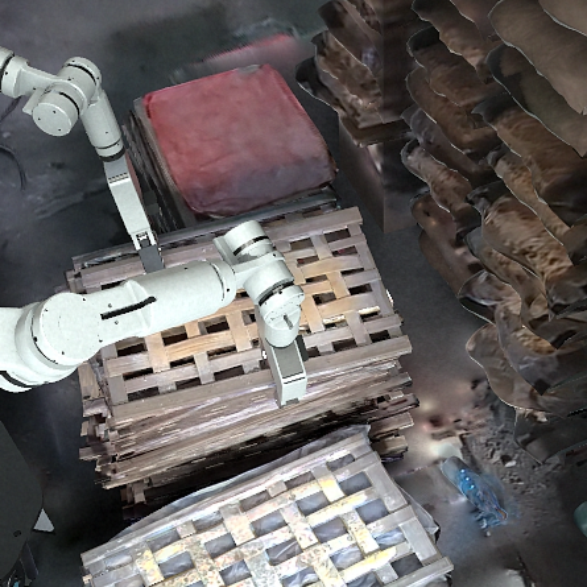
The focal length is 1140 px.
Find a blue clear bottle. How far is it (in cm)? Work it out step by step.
Position in the image: (487, 496)
Edge pixels: (446, 460), (505, 519)
Apparent span = sqrt((505 - 446)^2 + (519 - 460)^2) = 83 px
True span: about 16.7 cm
Depth = focal length * true span / apparent span = 1140 * 16.7 / 83 = 229.4 cm
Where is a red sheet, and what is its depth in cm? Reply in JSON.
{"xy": [249, 157], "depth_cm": 259.4}
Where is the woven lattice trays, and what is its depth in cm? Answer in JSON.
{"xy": [319, 338], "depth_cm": 203.0}
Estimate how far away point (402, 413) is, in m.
2.281
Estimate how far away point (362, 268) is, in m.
2.166
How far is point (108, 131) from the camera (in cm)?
190.7
